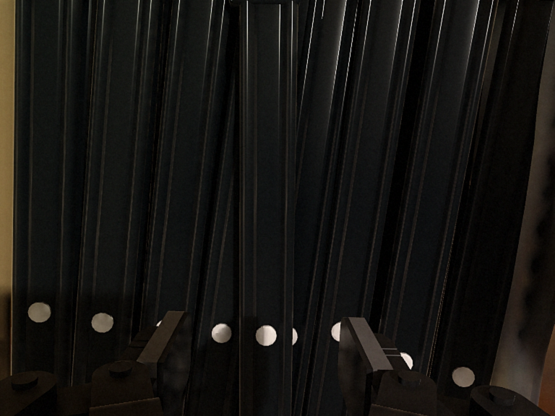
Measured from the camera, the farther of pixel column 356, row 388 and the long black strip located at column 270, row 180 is the long black strip located at column 270, row 180.
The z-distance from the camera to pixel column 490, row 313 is 23 centimeters.
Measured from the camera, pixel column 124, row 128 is 22 centimeters away.
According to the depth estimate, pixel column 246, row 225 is 23 centimeters from the camera.
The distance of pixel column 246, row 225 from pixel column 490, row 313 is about 13 centimeters.
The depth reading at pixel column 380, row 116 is 23 centimeters.
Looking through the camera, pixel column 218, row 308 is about 24 centimeters away.
